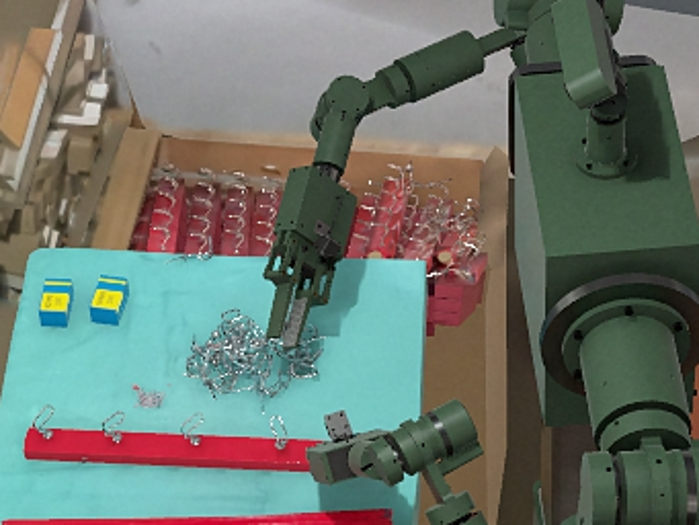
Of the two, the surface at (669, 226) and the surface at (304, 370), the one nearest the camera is the surface at (669, 226).
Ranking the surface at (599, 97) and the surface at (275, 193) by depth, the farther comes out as the surface at (275, 193).
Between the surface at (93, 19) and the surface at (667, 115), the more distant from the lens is the surface at (93, 19).
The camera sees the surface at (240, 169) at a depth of 482 cm.
